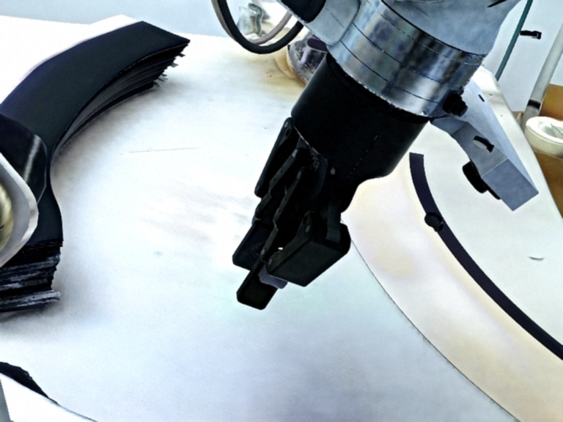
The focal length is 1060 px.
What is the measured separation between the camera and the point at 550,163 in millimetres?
1728

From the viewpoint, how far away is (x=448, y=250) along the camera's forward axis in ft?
3.334

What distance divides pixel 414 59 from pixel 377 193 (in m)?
0.525

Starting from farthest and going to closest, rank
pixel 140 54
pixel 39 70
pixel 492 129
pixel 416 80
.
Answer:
1. pixel 140 54
2. pixel 39 70
3. pixel 492 129
4. pixel 416 80

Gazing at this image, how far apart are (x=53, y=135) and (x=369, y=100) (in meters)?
0.454

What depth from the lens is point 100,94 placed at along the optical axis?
1.127 meters

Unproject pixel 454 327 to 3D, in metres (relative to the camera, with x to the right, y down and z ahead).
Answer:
(0.147, 0.099, 0.897)

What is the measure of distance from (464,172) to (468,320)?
0.290 m

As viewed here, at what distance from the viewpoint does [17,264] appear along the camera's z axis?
817 mm

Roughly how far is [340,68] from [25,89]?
0.545 meters

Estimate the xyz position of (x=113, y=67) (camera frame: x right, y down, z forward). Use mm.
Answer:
(-184, -157, 1158)

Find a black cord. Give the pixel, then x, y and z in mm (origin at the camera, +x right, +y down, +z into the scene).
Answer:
(250, 45), at (-42, -222, 1414)

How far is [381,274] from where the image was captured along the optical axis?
3.157ft

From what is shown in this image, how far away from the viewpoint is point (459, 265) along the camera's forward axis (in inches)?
39.09

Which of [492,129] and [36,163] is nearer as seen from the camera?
[36,163]

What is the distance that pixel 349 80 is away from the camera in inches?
24.48

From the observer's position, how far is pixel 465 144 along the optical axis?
2.084 feet

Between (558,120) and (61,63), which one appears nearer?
(61,63)
